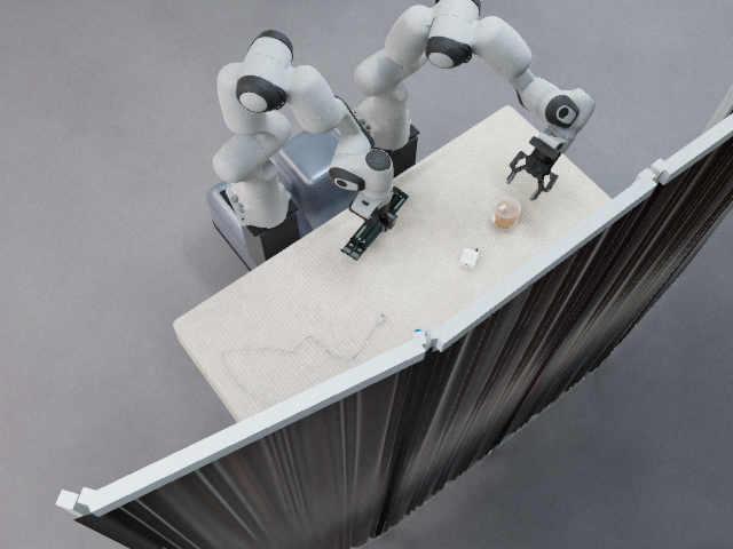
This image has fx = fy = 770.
Which is the more faraway one, pixel (528, 277) or the black folded laptop stand seen at (365, 236)? Answer in a sentence.
The black folded laptop stand seen at (365, 236) is the farther one.
Let me know the depth of pixel (550, 85). Answer in a sentence.
The depth is 2.19 m.
So how far is the black folded laptop stand seen at (365, 236) from pixel (406, 18)? Tell me briefly.
0.65 m
Which has more distance from the camera: pixel (354, 371) or pixel (402, 127)? Answer in a sentence.
Pixel (402, 127) is farther.
Give the depth of pixel (332, 122) relative to the camera. Tell me briefly.
Looks like 1.94 m.
